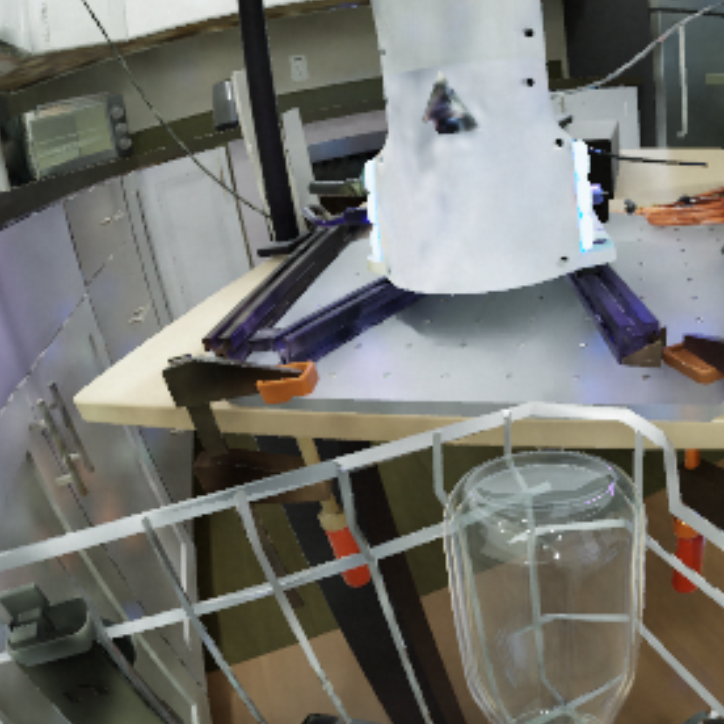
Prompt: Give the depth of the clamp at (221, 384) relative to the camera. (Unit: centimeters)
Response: 38 cm

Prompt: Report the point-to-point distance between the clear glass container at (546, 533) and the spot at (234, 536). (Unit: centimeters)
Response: 137 cm

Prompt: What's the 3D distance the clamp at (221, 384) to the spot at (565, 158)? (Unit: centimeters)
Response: 26 cm

